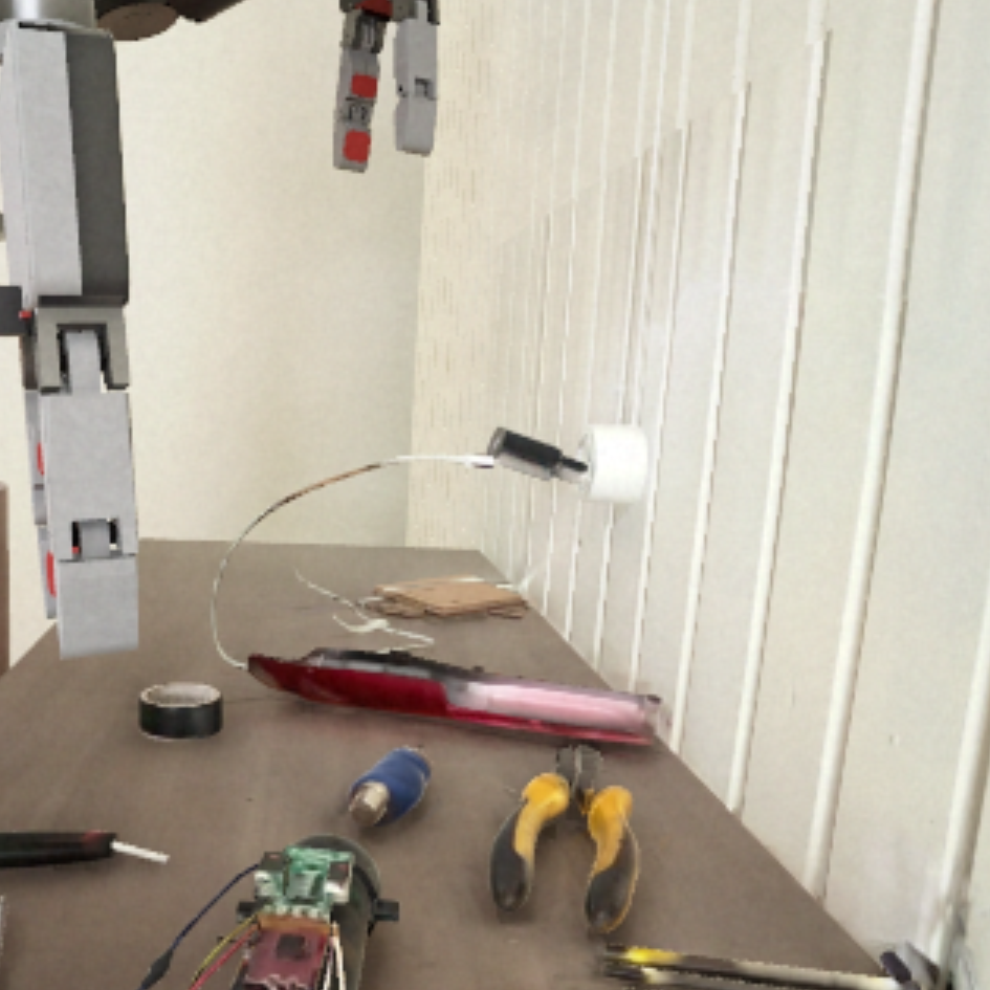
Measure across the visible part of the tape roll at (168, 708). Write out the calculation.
Actual size: about 4.6 cm
Opposite edges: (139, 711), (222, 711)
Size in the image = 222 - 139 = 83 px
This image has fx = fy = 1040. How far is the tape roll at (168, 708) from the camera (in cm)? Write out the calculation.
Distance from the camera = focal length * actual size / size in the image = 1040 * 4.6 / 83 = 57.6 cm
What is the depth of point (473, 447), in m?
1.36
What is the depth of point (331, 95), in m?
2.03
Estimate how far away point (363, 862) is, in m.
0.36
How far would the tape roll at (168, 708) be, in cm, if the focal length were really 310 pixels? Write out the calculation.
Distance from the camera = focal length * actual size / size in the image = 310 * 4.6 / 83 = 17.2 cm
